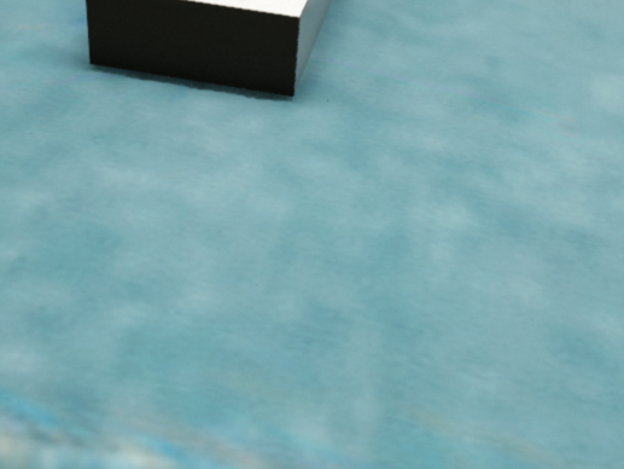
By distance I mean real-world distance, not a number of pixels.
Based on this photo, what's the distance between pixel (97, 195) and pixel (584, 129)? 0.151 m.
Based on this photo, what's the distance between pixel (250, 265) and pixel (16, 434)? 0.070 m.
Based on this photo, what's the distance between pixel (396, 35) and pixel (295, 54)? 0.064 m.
